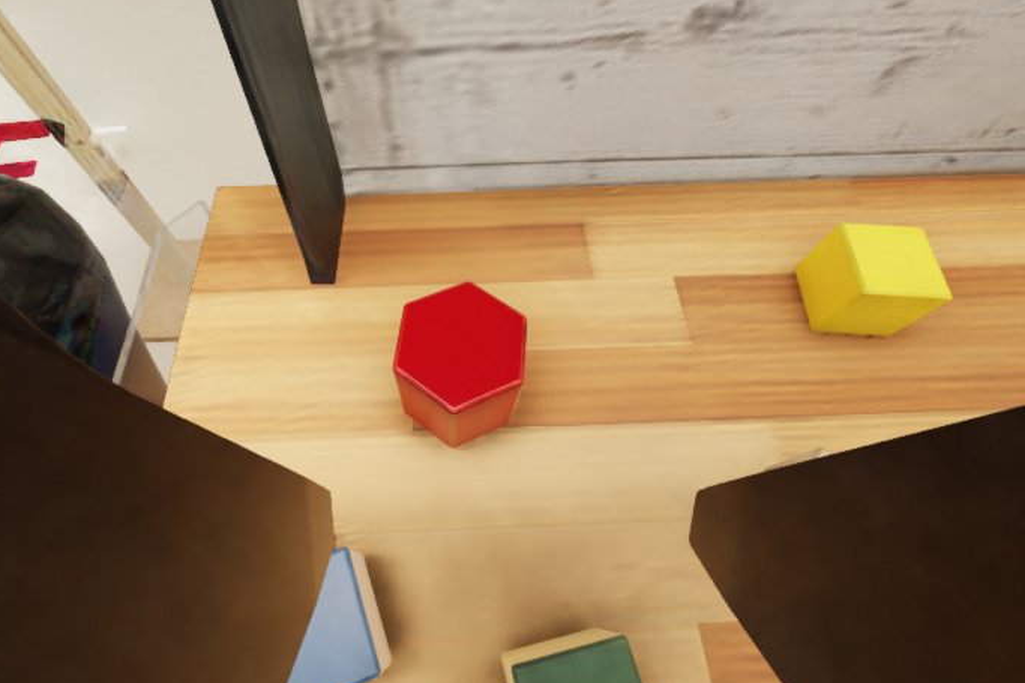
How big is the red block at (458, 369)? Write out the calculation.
True size ≈ 5.4 cm
Opposite edges: (454, 448), (463, 282)
Apparent size = √((463 − 454)² + (448 − 282)²) = 166 px
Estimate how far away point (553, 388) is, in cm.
18.7
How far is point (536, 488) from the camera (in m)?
0.170
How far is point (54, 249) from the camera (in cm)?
35.1
